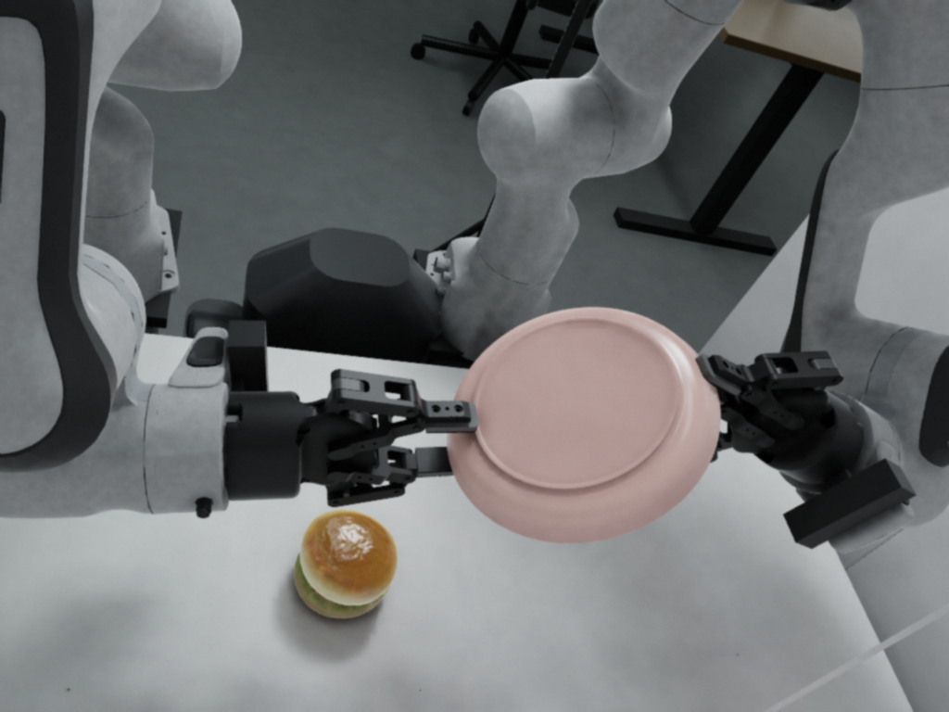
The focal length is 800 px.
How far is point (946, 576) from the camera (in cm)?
87.2
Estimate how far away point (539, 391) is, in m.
0.578
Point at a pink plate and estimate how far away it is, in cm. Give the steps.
Position in the image: (623, 400)
Endpoints: (462, 490), (696, 363)
Size in the image = sqrt((696 - 462)**2 + (490 - 363)**2) = 266 px
True size ~ 18.7 cm
Depth = focal length * true size / size in the image = 800 * 18.7 / 266 = 56.2 cm
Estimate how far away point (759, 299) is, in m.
1.159
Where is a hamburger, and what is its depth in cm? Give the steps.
Position in the image: (358, 565)
Endpoints: (328, 616), (362, 513)
Size in the image = sqrt((362 - 328)**2 + (616 - 513)**2) = 108 px
True size ~ 9.0 cm
Depth = focal length * true size / size in the image = 800 * 9.0 / 108 = 66.7 cm
